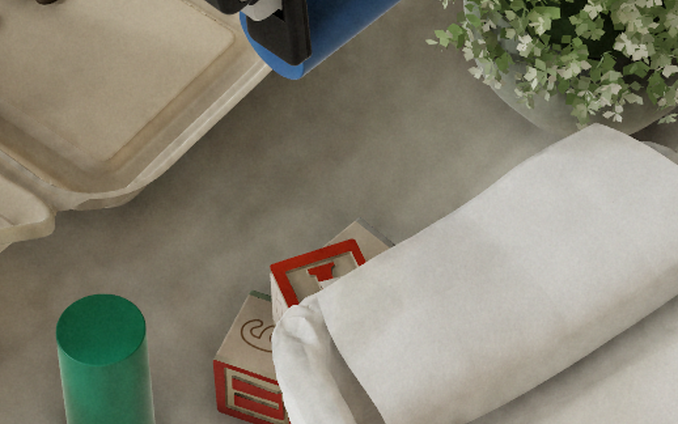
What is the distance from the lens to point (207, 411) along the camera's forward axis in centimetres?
115.2

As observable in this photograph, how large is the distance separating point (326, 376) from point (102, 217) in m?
0.175

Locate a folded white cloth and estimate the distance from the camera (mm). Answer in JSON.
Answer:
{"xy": [478, 336], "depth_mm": 1047}

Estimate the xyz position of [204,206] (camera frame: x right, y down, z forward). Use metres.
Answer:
(-0.046, -0.002, 1.204)

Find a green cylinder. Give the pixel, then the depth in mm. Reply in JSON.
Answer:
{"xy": [119, 399], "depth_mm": 1108}

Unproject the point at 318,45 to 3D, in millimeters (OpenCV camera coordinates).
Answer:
(-6, -51, 1063)

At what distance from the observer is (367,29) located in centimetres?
125.0

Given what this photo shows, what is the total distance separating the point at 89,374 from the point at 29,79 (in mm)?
171

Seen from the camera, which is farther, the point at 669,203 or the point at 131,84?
the point at 131,84

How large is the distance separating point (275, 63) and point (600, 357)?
0.135m

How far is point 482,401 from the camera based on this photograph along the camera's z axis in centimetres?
105.1

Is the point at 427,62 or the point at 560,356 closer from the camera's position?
the point at 560,356

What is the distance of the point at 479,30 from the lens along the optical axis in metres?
1.176

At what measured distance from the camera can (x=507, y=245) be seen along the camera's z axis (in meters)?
1.070

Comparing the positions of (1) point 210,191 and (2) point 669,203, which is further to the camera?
(1) point 210,191

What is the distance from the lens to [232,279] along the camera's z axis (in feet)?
3.886

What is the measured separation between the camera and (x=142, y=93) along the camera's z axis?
1.227m

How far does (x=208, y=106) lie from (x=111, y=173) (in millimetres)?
44

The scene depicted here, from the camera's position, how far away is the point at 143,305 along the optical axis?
117.9 cm
